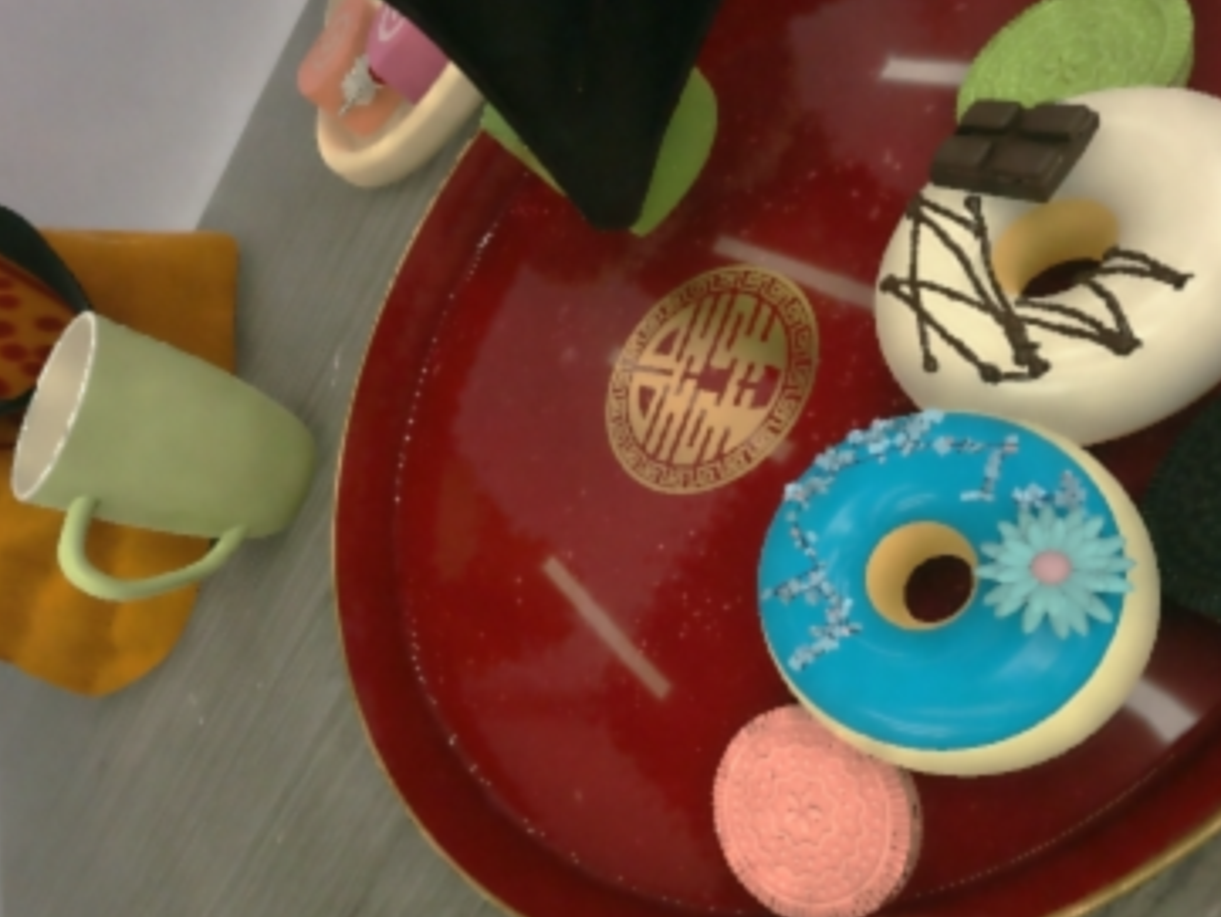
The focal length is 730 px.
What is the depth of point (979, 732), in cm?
11.8
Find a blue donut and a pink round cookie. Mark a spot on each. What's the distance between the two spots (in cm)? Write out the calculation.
Blue donut: pixel (1009, 488), depth ≈ 12.3 cm
Pink round cookie: pixel (786, 844), depth ≈ 15.5 cm
Offset across the image ≈ 7.9 cm
Depth offset = 15.5 - 12.3 = 3.2 cm
Total distance = sqrt(offset across the image^2 + depth offset^2) = sqrt(7.9^2 + 3.2^2) = 8.5 cm
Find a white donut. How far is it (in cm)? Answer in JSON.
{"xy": [1002, 181], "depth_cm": 13.5}
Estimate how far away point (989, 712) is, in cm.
11.7
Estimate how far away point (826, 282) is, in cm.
19.5
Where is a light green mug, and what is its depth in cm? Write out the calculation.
Pixel: (150, 438)
Edges: (94, 595), (209, 366)
Size in the image = sqrt((209 - 94)^2 + (595 - 366)^2) = 256 px
Physical size ≈ 10.6 cm
Distance from the camera = focal length * physical size / size in the image = 730 * 10.6 / 256 = 30.2 cm
